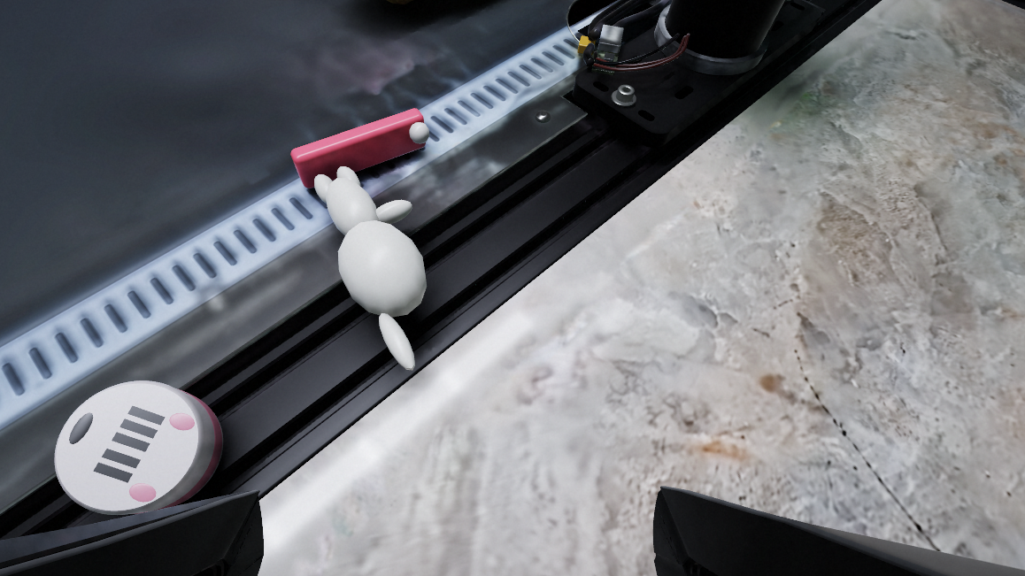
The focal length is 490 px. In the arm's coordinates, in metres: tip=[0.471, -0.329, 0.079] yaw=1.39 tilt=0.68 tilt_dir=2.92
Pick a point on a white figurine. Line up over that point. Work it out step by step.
White figurine: at (370, 247)
Going straight down, the gripper lands at: (463, 561)
Error right in the picture: about -0.042 m
Error up in the picture: about 0.116 m
Picture right, in the arm's axes = (cos(yaw), sin(yaw)) = (cos(1.39), sin(1.39)) = (0.180, 0.984)
Picture up, in the arm's axes = (-sin(yaw), cos(yaw)) = (-0.984, 0.180)
Move = error right * picture right + error up * picture up = -0.042 * (0.180, 0.984) + 0.116 * (-0.984, 0.180) = (-0.122, -0.020) m
Target = tip + move = (0.471, -0.329) + (-0.122, -0.020) = (0.349, -0.349) m
Distance to move = sqrt((-0.122)^2 + (-0.020)^2) = 0.124 m
Already lined up (within 0.02 m)? 0.124 >= 0.02, so no
